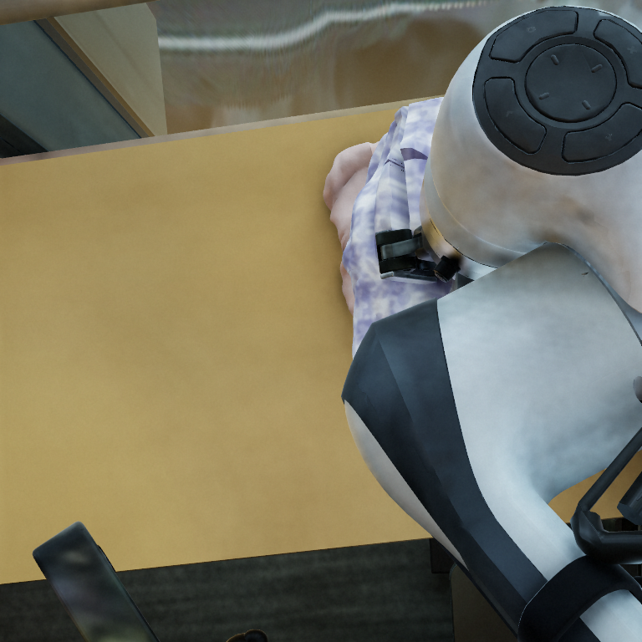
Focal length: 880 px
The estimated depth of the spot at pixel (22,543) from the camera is 0.921 m.
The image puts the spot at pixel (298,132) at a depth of 0.945 m.
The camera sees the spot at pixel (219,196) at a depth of 0.945 m.
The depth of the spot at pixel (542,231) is 0.356 m.
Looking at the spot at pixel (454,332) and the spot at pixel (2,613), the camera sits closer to the spot at pixel (454,332).
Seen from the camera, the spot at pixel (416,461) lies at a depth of 0.331 m.
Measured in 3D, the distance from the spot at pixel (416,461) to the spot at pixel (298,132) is 0.668 m.
